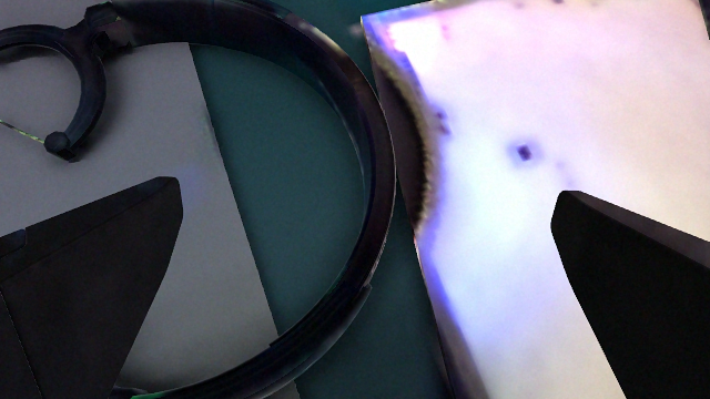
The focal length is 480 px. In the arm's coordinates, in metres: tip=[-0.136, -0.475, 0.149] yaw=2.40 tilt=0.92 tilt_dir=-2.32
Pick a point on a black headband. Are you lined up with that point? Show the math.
Black headband: at (293, 356)
Spot straight below the gripper: (357, 270)
Gap right in the image ≈ -0.019 m
Gap up in the image ≈ -0.028 m
Image right, in the arm's axes = (cos(yaw), sin(yaw)) = (cos(2.40), sin(2.40)) = (-0.737, 0.675)
Image up, in the arm's axes = (-sin(yaw), cos(yaw)) = (-0.675, -0.737)
Move = gap right × image right + gap up × image up = -0.019 × (-0.737, 0.675) + (-0.028) × (-0.675, -0.737) = (0.033, 0.008) m
New position = tip + move = (-0.136, -0.475) + (0.033, 0.008) = (-0.103, -0.467) m
Distance to move = √(0.033² + 0.008²) = 0.034 m
Lined up (within 0.02 m)? 0.034 ≥ 0.02, so no
